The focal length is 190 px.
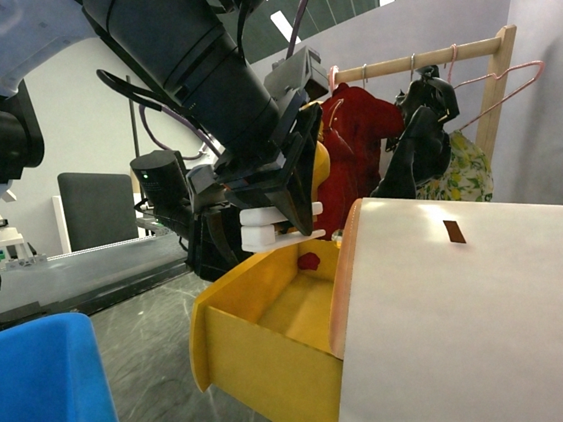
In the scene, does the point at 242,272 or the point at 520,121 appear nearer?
the point at 242,272

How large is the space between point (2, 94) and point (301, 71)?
311 millimetres

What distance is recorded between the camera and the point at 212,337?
0.498ft

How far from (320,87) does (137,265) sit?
28.80 inches

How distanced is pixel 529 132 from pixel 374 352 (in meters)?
0.61

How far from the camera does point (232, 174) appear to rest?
0.14 meters

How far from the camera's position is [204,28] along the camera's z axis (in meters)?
0.10

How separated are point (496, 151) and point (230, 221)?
74.8cm

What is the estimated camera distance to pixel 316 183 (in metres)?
0.36

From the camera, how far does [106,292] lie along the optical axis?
454 millimetres

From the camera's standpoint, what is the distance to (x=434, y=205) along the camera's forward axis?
0.14 meters

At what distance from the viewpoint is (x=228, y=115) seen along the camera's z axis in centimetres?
12.7

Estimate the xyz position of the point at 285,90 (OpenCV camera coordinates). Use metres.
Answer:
(0.004, -0.110, 0.169)

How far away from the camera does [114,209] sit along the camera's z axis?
1370 mm

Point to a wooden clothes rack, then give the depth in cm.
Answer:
(504,43), 37.9 cm

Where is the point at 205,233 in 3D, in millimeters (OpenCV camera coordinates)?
(-100, 30, 243)

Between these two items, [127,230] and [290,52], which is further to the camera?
[127,230]

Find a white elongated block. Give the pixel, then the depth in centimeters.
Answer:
[268,220], 15.3 centimeters

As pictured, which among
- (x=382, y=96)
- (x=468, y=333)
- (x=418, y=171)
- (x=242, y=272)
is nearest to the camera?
(x=468, y=333)

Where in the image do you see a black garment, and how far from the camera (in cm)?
(430, 159), 30.6 cm
